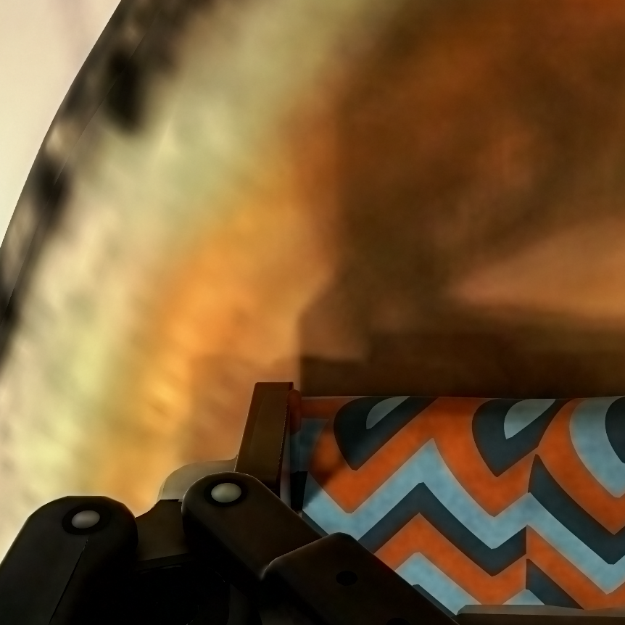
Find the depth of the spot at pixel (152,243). 16.6 centimetres
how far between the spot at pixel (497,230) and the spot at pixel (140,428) 8.8 centimetres
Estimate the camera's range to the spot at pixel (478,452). 14.7 centimetres
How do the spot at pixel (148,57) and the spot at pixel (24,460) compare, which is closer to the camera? the spot at pixel (148,57)
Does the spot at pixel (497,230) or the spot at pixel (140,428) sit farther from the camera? the spot at pixel (140,428)
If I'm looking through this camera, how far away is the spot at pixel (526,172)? 15.0 centimetres
